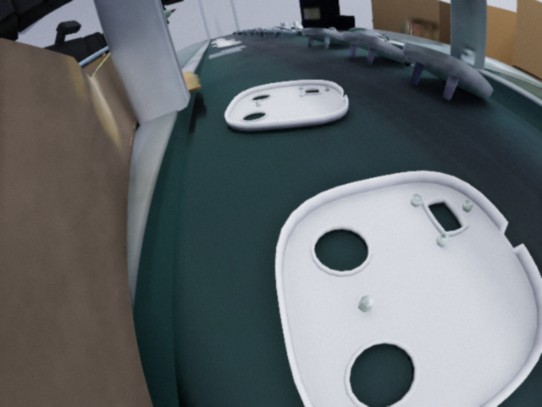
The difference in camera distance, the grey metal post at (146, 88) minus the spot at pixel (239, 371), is 9.4 cm.
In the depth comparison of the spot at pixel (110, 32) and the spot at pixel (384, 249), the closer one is the spot at pixel (384, 249).
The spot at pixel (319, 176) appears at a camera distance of 12.6 cm.
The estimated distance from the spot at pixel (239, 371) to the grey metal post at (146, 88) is 20.0 cm.
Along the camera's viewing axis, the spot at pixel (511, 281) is 5.6 cm out.
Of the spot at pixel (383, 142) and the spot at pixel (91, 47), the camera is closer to the spot at pixel (383, 142).
